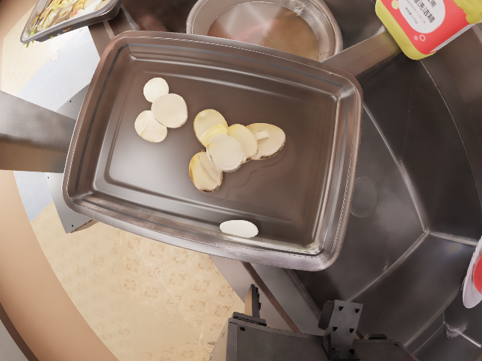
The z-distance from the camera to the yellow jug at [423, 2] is 17.5 centimeters.
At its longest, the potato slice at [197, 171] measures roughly 4.6 centimeters.
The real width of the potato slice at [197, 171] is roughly 3.2 centimeters.
